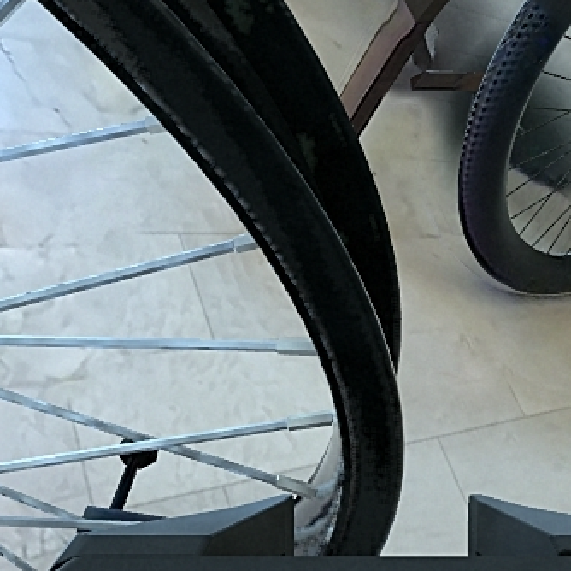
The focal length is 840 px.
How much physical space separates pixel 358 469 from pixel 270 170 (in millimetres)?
90

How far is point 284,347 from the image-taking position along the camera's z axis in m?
0.19

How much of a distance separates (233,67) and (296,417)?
9.9cm

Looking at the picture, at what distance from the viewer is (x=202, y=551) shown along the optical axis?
0.361 ft

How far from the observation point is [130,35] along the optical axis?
0.357 ft

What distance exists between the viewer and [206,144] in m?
0.12

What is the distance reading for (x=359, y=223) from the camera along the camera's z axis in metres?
0.18

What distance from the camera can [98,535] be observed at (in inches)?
4.51

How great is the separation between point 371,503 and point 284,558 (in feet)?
0.32

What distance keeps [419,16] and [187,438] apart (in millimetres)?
1371

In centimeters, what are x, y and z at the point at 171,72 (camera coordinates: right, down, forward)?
(-1.5, -2.9, 11.3)

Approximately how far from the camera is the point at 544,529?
115 mm

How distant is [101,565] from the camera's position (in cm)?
10.8

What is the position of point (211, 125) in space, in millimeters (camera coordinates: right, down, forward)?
(-10, -23, 119)

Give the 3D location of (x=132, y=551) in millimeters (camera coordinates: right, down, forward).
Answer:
(-18, 32, 110)

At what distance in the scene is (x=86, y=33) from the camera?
0.11 meters

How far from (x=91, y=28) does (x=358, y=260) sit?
95 millimetres

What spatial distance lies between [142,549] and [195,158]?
5.4 centimetres
